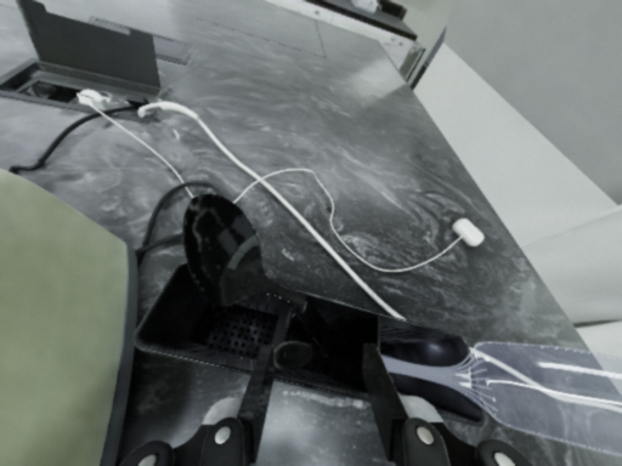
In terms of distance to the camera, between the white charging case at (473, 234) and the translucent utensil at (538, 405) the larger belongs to the white charging case.
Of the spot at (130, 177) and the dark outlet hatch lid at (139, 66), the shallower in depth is the spot at (130, 177).
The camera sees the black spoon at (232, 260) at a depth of 14 centimeters.
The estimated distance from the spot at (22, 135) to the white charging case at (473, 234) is 77 centimeters.
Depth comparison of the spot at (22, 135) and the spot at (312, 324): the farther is the spot at (22, 135).
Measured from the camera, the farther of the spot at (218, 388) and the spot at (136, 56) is the spot at (136, 56).
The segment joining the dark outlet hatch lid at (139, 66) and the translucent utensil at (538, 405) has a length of 72 centimeters.
